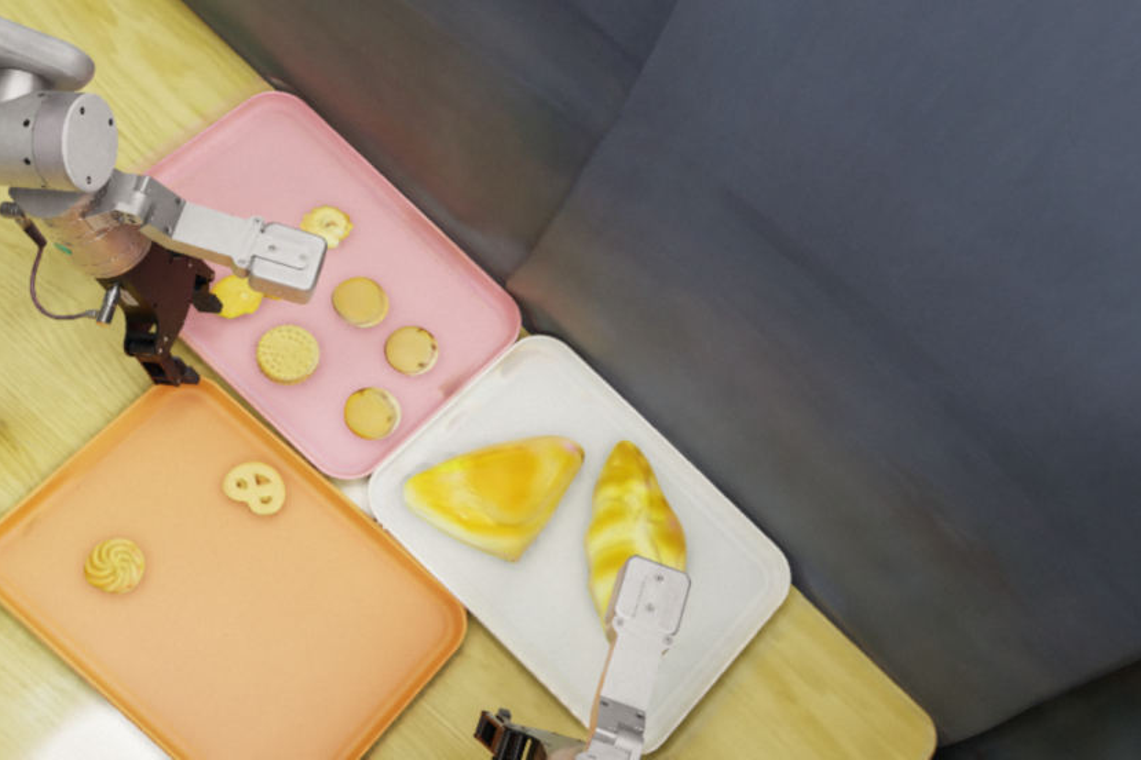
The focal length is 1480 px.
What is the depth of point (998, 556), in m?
1.000
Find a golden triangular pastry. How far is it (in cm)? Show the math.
Position in the image: (464, 488)
Opposite edges: (454, 455), (554, 513)
Span in the image = sqrt((554 - 454)**2 + (513 - 455)**2) = 116 px
True span ~ 9.2 cm
Distance from the camera = focal length * true span / span in the image = 1480 * 9.2 / 116 = 117.4 cm
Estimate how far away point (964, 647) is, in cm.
110.7
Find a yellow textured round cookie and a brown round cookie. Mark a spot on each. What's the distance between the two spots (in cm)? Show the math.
Yellow textured round cookie: at (280, 344), depth ~ 115.8 cm
Brown round cookie: at (359, 300), depth ~ 119.8 cm
Difference in the image plane ~ 6.4 cm
Depth difference = 119.8 - 115.8 = 4.0 cm
Distance = sqrt(difference in the image plane**2 + depth difference**2) = sqrt(6.4**2 + 4.0**2) = 7.5 cm
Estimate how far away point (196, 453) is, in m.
1.117
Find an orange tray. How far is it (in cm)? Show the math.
Position in the image: (256, 673)
Opposite edges: (70, 457), (380, 735)
Span in the image = sqrt((380 - 70)**2 + (735 - 457)**2) = 416 px
True span ~ 30.4 cm
Distance from the camera = focal length * true span / span in the image = 1480 * 30.4 / 416 = 108.2 cm
